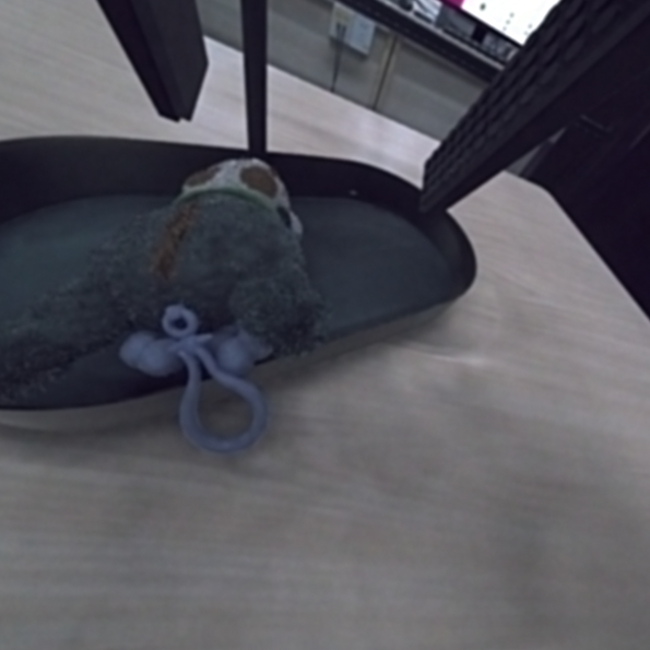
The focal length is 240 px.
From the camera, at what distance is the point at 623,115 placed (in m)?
0.730

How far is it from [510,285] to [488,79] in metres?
1.012

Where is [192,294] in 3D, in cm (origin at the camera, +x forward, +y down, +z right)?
(8.3, -1.0, -3.9)

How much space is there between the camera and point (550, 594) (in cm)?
9.7

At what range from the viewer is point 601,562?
0.349 ft

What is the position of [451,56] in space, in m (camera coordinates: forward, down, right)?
(0.713, -0.864, 0.419)

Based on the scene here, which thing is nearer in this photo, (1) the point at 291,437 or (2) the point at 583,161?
(1) the point at 291,437

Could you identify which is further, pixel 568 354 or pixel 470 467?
pixel 568 354

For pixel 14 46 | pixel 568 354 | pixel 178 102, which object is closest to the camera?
pixel 178 102

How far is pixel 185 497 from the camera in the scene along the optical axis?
0.098 metres

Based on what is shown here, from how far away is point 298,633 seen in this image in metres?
0.084

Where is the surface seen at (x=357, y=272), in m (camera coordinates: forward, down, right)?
(0.180, -0.040, 0.028)

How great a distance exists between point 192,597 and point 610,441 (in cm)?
24.8

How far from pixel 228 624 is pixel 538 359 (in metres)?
0.230

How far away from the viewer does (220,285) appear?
0.082 metres

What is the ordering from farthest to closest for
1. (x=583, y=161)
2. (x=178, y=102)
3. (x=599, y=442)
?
(x=583, y=161) > (x=599, y=442) > (x=178, y=102)

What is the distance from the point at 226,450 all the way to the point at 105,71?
36.7 cm

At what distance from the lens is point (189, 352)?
0.082 metres

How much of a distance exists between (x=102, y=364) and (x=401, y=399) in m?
0.140

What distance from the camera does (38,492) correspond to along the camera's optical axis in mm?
94

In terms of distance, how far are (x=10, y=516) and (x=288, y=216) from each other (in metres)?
0.143

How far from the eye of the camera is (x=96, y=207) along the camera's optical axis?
0.162 m

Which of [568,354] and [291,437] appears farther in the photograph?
[568,354]
